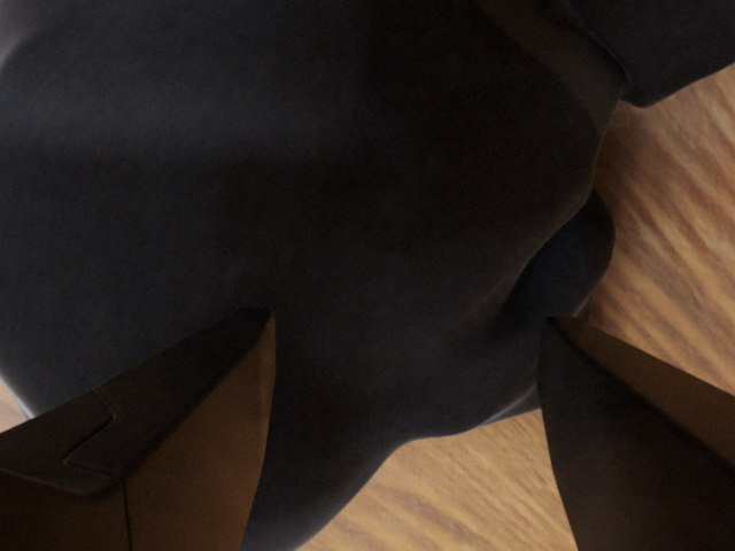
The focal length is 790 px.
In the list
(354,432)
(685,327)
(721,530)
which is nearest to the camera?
(721,530)

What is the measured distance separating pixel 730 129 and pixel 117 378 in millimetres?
155

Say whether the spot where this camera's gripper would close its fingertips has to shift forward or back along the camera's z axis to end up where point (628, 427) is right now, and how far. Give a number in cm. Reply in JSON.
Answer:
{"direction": "back", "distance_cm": 3.2}

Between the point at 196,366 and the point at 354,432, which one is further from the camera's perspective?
the point at 354,432

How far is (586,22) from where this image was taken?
0.130m

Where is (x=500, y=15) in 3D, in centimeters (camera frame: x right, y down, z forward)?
(2.1, -4.2, 12.6)

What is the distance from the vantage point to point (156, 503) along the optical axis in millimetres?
63

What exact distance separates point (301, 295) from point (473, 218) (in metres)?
0.031

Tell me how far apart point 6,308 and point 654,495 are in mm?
105

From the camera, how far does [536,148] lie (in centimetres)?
13.1

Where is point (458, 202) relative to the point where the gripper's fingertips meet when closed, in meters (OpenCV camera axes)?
(0.009, -0.022, 0.020)

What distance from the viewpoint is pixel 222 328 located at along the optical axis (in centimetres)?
9.4

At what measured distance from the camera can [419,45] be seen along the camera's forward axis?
12.3cm

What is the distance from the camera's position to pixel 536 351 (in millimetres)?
155

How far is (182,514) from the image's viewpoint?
7.0 cm

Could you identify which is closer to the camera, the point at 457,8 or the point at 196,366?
the point at 196,366

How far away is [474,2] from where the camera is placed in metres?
0.124

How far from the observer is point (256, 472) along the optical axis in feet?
0.313

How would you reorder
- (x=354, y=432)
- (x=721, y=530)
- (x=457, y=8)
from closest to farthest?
(x=721, y=530) < (x=457, y=8) < (x=354, y=432)

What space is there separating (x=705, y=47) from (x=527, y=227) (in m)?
0.043

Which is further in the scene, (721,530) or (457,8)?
(457,8)

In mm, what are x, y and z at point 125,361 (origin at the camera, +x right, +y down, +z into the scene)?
(-38, 13, 124)

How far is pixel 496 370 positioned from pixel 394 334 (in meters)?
0.026

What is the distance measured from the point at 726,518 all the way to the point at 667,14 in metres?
0.093

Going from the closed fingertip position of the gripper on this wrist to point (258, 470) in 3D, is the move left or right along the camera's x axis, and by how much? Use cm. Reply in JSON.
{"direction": "left", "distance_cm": 1.9}

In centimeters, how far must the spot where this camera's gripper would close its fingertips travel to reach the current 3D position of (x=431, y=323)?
3.3

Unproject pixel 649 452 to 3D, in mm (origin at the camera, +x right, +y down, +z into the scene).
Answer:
(26, 17, 73)
